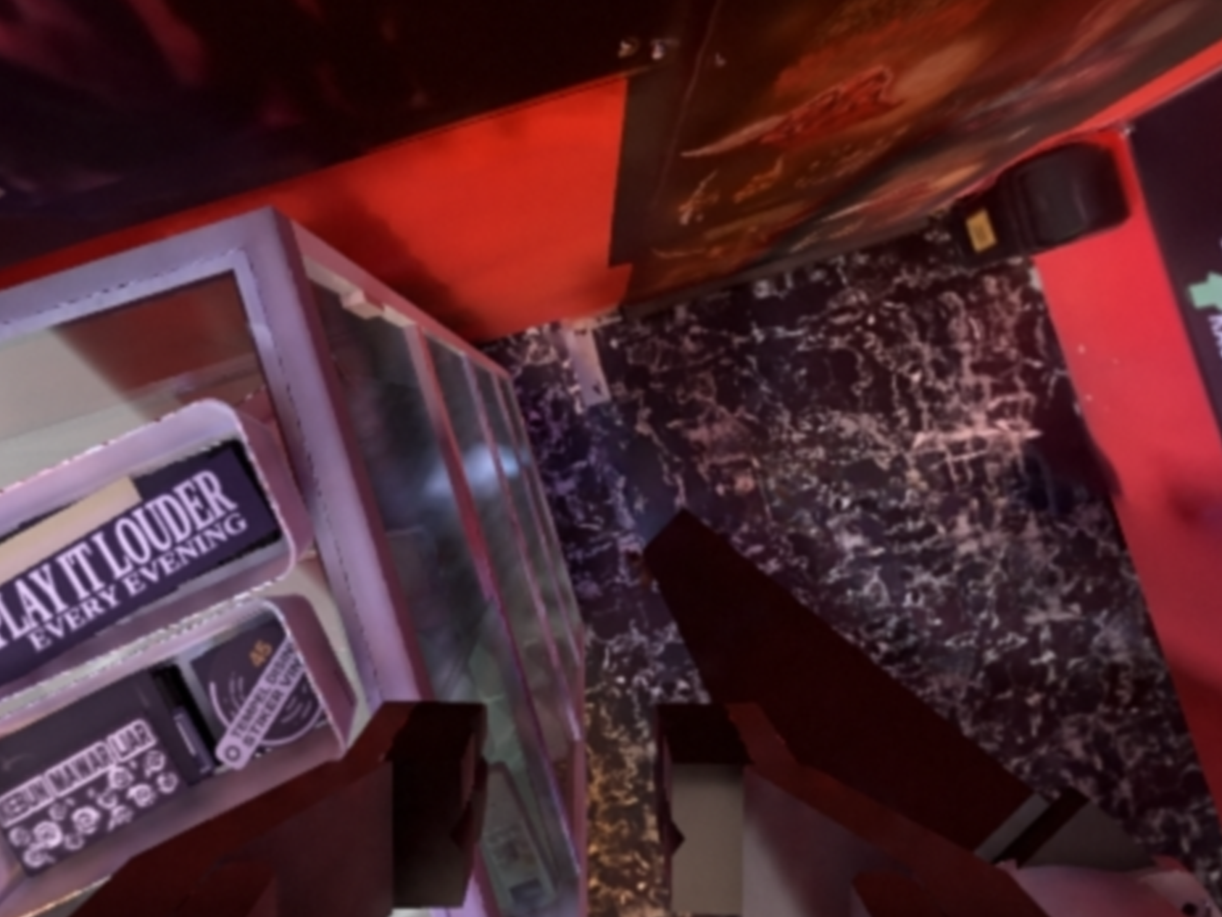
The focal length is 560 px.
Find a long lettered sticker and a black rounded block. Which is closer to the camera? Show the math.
Long lettered sticker: at (164, 559), depth ≈ 26.7 cm
Black rounded block: at (1081, 193), depth ≈ 96.1 cm
Depths: 26.7 < 96.1
Closer: long lettered sticker
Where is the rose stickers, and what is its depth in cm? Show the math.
Position in the image: (64, 802)
Opposite edges: (63, 754), (109, 835)
Span in pixels = √((109 − 63)² + (835 − 754)²) = 93 px
Physical span ≈ 4.5 cm
Depth = focal length × physical span ÷ span in pixels = 560 × 4.5 ÷ 93 = 27.1 cm
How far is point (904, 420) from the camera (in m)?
1.257
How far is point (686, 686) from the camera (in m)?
1.283
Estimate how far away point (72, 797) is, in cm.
27.1
